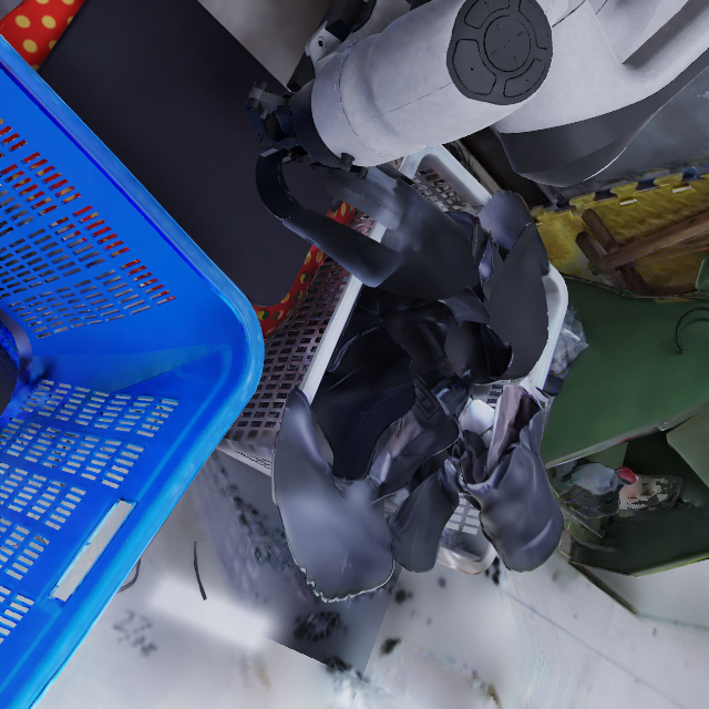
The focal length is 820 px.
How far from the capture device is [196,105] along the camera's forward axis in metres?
0.930

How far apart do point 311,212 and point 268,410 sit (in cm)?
35.8

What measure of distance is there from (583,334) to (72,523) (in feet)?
3.318

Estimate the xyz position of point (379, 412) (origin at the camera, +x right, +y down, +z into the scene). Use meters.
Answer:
(0.030, 0.069, 0.974)

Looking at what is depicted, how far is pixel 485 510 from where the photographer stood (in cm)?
106.9

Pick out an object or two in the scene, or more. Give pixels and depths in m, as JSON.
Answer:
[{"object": "blue plastic basket", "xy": [212, 345], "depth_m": 0.799}, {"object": "wooden stool", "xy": [641, 254], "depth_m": 1.473}, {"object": "white perforated basket", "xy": [252, 444], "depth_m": 1.064}]

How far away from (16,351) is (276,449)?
0.992 ft

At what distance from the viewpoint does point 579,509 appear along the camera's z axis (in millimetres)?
1602

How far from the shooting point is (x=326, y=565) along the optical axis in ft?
3.108

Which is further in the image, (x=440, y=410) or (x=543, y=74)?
(x=440, y=410)

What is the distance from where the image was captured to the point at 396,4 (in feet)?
2.038

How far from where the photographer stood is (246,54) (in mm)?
980

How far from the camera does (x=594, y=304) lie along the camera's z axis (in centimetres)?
149.7

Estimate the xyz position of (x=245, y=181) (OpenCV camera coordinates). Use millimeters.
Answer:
(-129, -205, 971)

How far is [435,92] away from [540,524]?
736mm

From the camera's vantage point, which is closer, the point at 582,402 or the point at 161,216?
the point at 161,216

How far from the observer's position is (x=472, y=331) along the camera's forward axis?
120.1 cm

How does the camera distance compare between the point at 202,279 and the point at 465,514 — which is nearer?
the point at 202,279
